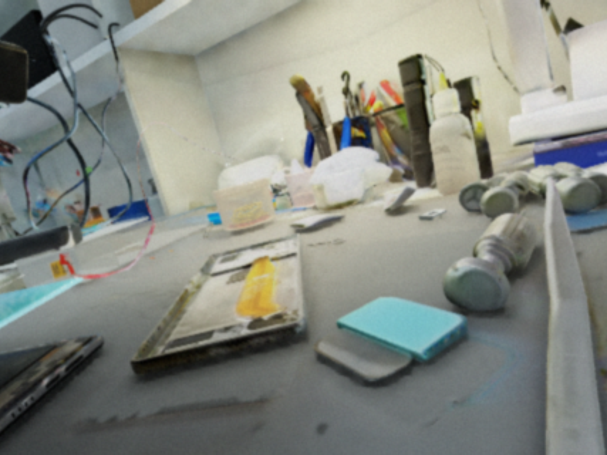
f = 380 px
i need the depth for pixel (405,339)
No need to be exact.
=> about 5 inches
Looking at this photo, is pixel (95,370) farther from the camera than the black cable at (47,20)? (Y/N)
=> N
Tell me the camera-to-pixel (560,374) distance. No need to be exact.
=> about 4 inches
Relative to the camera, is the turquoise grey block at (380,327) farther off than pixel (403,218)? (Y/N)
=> N
